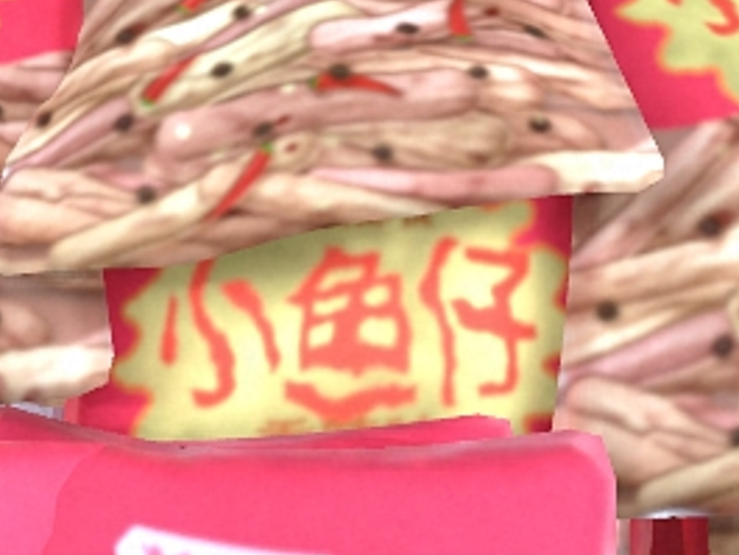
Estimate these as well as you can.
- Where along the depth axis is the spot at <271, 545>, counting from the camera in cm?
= 7.0
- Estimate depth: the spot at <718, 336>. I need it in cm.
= 8.3
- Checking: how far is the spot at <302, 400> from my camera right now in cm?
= 9.2
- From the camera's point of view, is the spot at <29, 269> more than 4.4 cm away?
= yes
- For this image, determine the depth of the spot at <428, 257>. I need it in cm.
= 9.6
